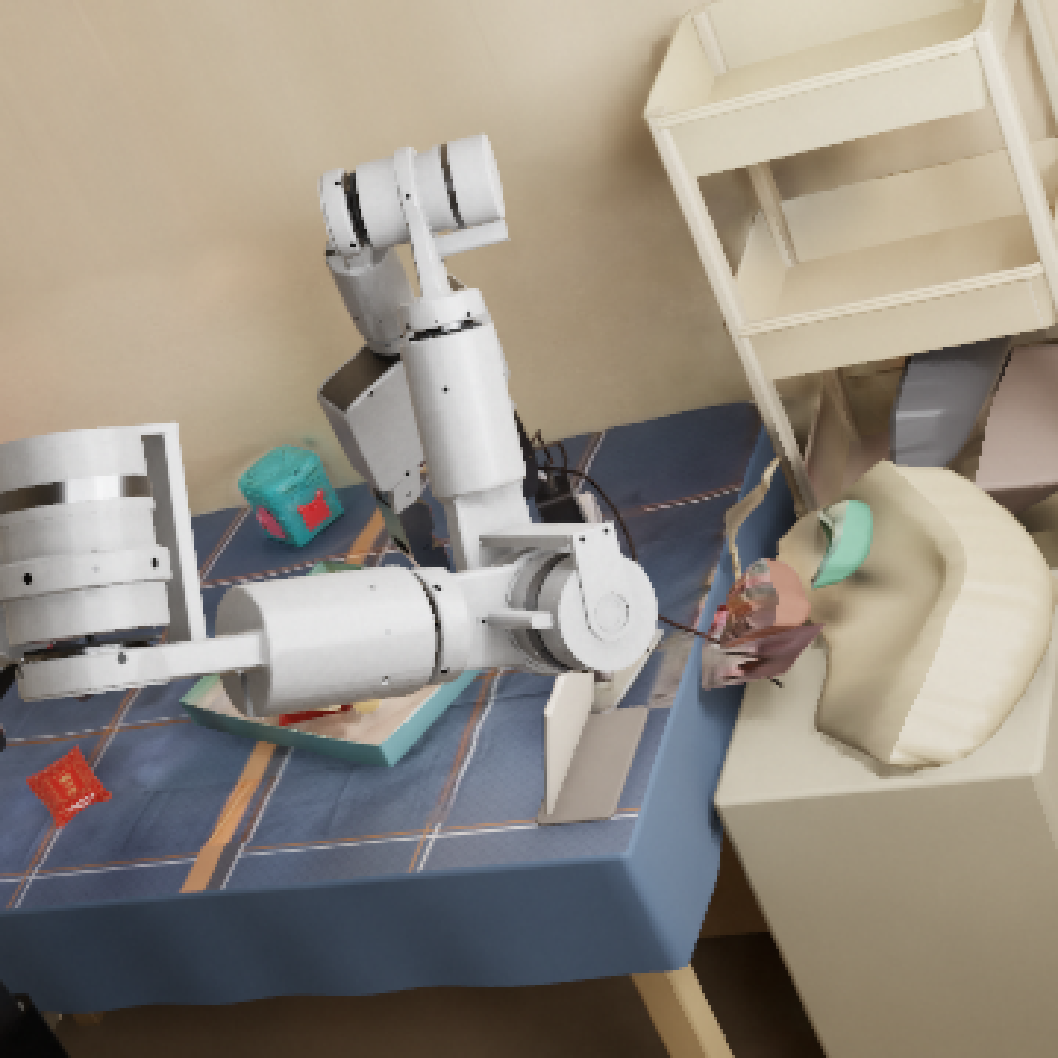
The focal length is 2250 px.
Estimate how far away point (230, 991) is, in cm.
207.2
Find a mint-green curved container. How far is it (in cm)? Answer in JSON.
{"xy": [856, 524], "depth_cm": 197.6}
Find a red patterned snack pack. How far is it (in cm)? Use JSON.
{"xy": [51, 786], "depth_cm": 225.4}
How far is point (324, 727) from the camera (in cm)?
214.9
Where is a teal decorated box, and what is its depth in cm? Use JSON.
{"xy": [301, 515], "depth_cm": 245.8}
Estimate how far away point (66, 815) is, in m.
2.208
